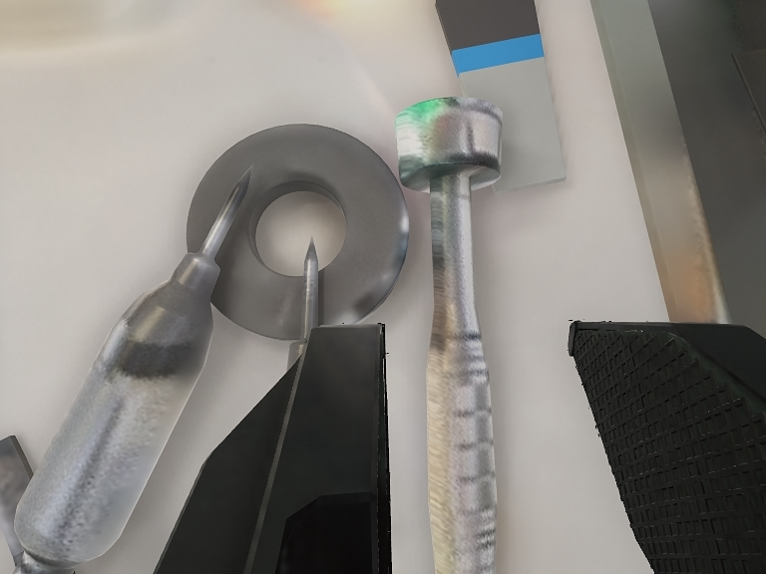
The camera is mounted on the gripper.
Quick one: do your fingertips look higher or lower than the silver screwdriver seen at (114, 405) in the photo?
higher

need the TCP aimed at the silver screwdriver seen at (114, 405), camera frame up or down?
down

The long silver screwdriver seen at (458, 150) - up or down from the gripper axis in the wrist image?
up

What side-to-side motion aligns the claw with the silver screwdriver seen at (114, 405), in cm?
left 6

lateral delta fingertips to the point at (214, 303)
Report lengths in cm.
left 5

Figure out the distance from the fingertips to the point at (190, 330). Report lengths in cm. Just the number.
6

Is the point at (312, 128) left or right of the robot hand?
left

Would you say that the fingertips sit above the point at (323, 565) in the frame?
yes

